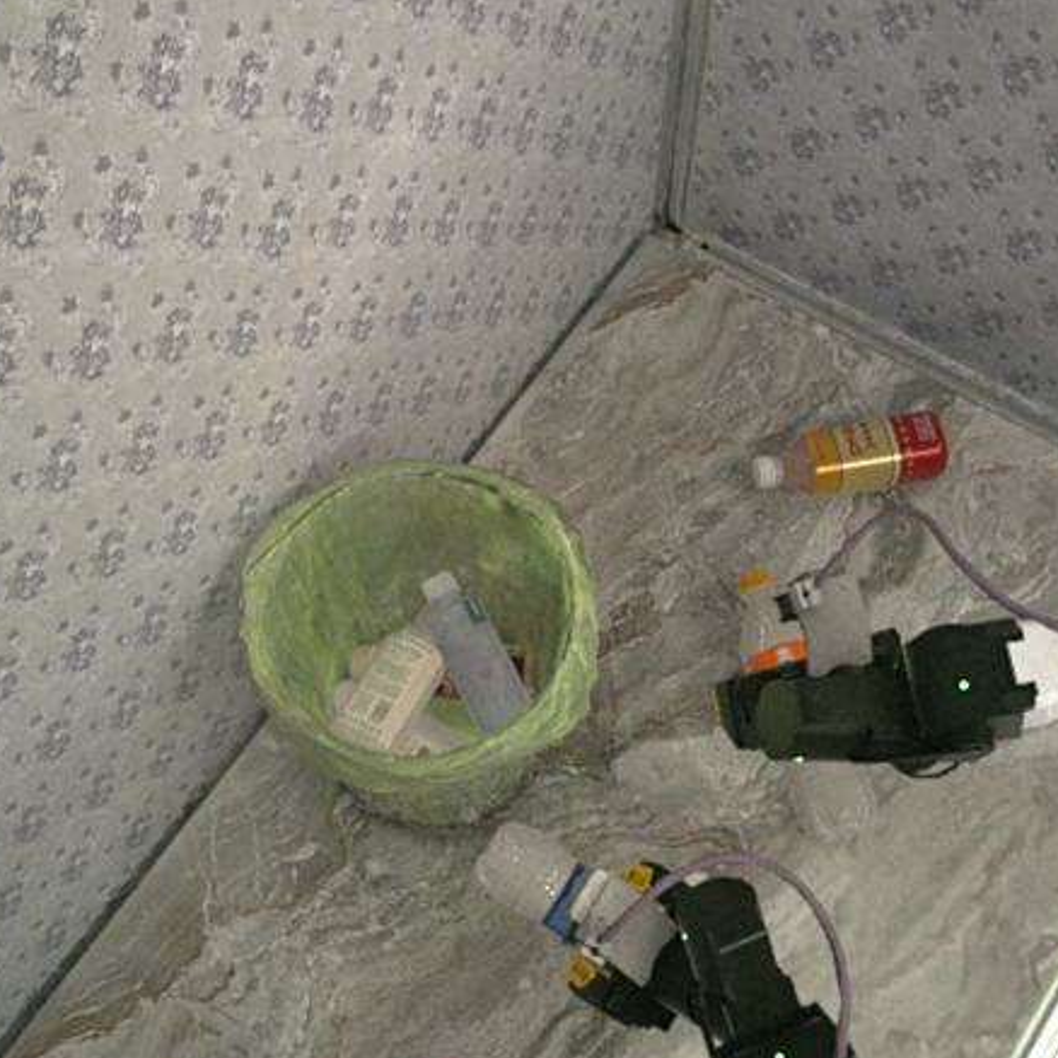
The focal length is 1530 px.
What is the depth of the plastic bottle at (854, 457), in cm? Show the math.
Actual size ≈ 16.6 cm
Edge pixels: (775, 471), (949, 442)
Size in pixels = √((949 - 775)² + (471 - 442)²) = 176 px
Distance = focal length × actual size / size in pixels = 1530 × 16.6 / 176 = 144.3 cm
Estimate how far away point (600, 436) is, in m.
1.581
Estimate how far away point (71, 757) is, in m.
1.208
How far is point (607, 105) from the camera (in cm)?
143.5
